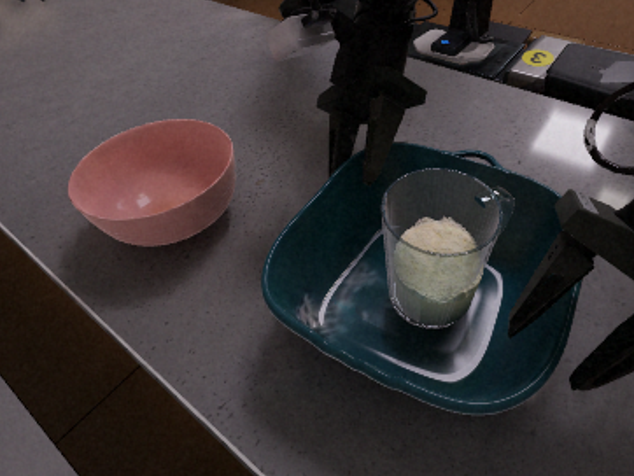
What's the biggest dimension of the clear cup? A rough figure will do. Reply in plain English.
Taking its longest dimension, the clear cup measures about 12 centimetres.
The clear cup — how wide is it in reality? A rough figure will do. Reply in plain English.
From the image, the width of the clear cup is estimated at 8 centimetres.
What's the distance between the clear cup at (x=419, y=280) and the pink bowl at (x=193, y=179)? A rough figure will do. Reply in plain English.
A straight line from the clear cup at (x=419, y=280) to the pink bowl at (x=193, y=179) would be 31 centimetres long.
